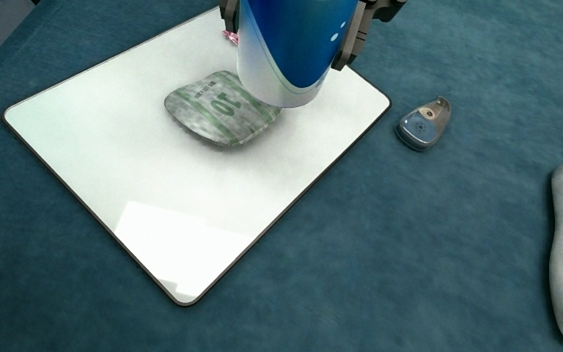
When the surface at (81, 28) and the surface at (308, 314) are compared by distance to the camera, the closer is the surface at (308, 314).
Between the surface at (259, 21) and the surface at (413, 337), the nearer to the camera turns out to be the surface at (259, 21).
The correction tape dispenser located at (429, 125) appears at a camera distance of 34.4 cm.
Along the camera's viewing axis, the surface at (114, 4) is 34.9 cm out.
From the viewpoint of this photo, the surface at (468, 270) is 29.4 cm away.
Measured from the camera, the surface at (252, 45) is 18.7 cm away.
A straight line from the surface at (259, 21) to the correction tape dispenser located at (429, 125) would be 24.6 cm long.
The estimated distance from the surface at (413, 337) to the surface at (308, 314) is 8.8 cm.
